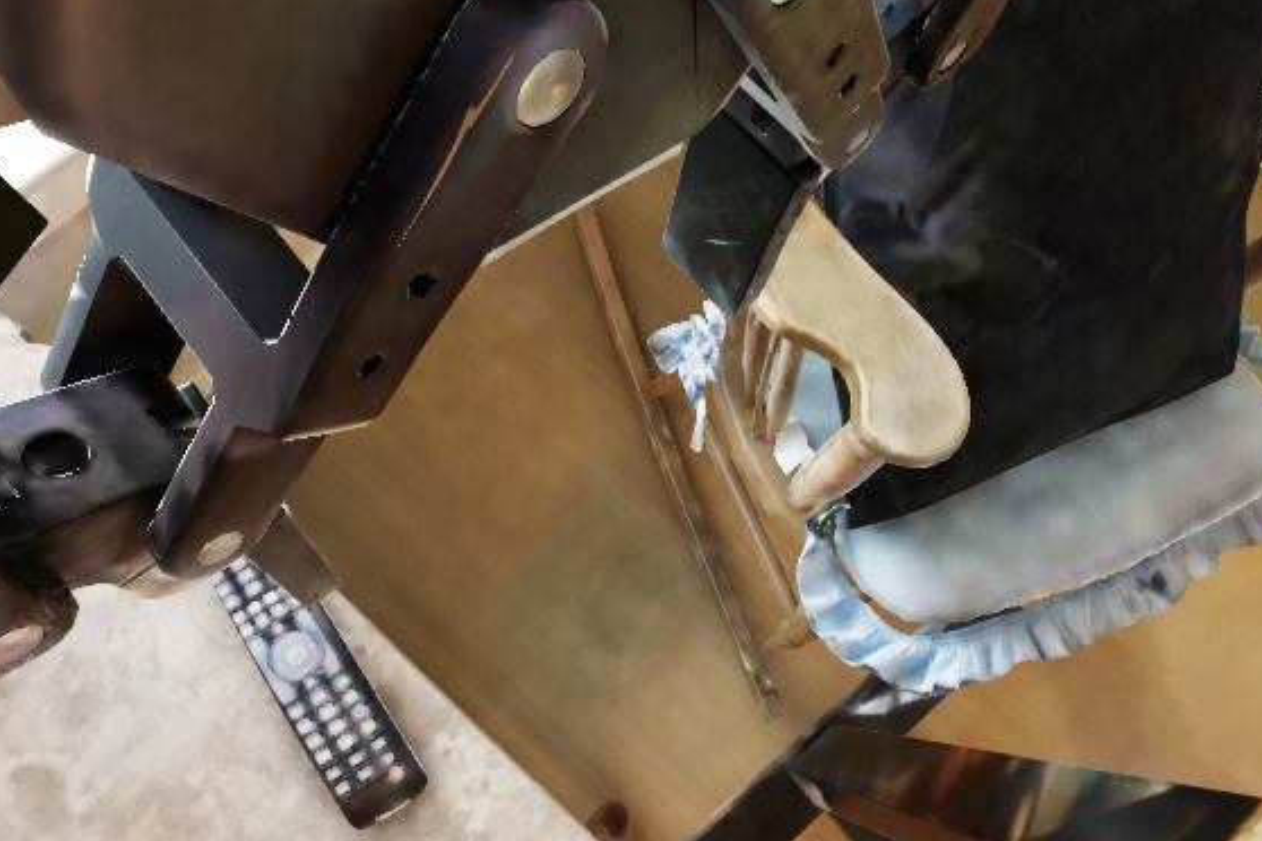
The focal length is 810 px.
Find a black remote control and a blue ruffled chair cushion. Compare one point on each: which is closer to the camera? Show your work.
Black remote control: pixel (362, 763), depth ~ 44.4 cm
Blue ruffled chair cushion: pixel (1129, 493), depth ~ 64.1 cm
Compare the depths: 44.4 < 64.1
Closer to the camera: black remote control
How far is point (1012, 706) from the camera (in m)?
1.064
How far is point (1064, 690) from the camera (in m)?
1.075
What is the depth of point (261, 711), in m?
0.464
